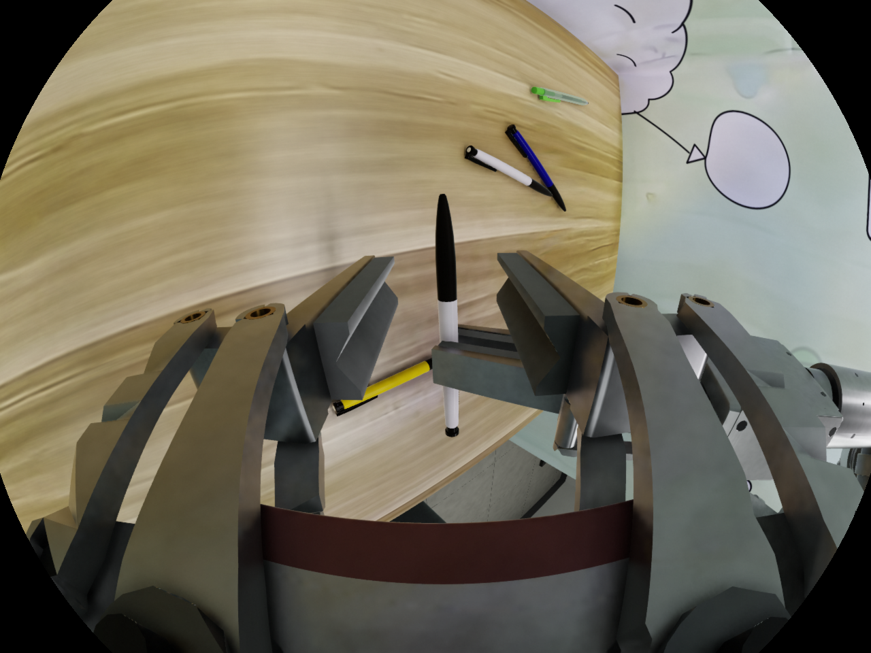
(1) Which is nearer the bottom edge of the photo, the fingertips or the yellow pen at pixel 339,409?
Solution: the yellow pen at pixel 339,409
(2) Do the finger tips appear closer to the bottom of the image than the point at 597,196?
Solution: yep
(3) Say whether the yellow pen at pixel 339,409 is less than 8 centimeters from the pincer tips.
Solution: nope
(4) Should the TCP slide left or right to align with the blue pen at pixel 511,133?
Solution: right
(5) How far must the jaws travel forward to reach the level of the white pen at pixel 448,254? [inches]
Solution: about 1.1 inches
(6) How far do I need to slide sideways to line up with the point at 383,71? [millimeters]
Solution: 45 millimeters to the left
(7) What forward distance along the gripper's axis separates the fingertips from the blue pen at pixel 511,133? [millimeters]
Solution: about 203 millimeters
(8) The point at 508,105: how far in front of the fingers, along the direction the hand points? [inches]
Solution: about 8.3 inches
